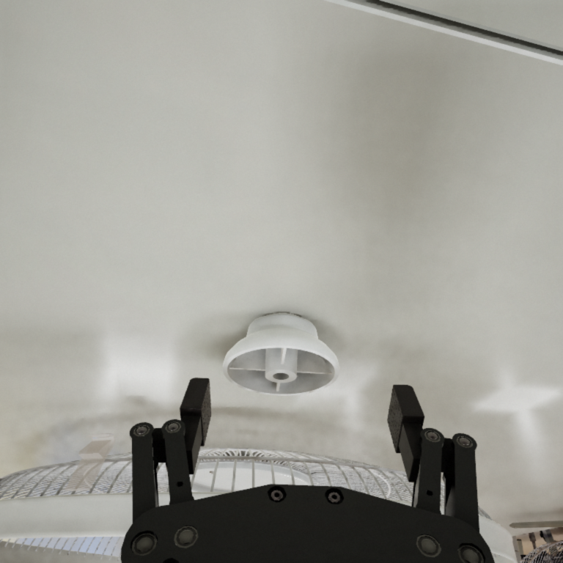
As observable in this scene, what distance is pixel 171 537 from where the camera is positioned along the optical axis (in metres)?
0.112

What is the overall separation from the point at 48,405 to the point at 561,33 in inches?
12.78

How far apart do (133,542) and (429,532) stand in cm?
7.4

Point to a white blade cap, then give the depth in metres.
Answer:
(290, 361), 0.194 metres

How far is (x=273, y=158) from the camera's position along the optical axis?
0.132 m

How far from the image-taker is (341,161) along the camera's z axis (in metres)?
0.132

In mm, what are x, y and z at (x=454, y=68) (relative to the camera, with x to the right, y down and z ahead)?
(42, -51, 109)

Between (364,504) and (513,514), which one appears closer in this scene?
(364,504)

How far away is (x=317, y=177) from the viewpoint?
137 millimetres

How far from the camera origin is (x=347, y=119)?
0.121m

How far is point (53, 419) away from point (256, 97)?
295mm

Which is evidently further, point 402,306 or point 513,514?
point 513,514

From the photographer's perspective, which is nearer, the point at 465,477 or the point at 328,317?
the point at 465,477

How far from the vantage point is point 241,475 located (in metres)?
0.419

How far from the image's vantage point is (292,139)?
0.414 feet

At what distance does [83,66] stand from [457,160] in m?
0.103

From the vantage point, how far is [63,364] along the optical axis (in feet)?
0.812

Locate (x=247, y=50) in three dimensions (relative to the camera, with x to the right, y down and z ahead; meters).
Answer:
(-0.008, -0.054, 0.106)
